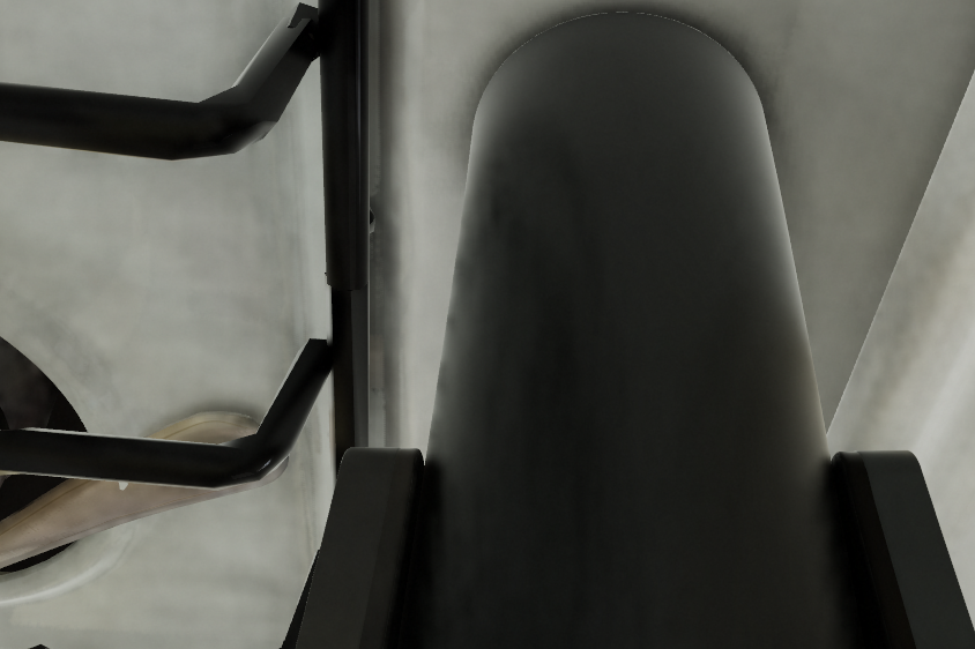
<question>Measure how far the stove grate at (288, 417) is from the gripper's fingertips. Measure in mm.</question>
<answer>78mm</answer>
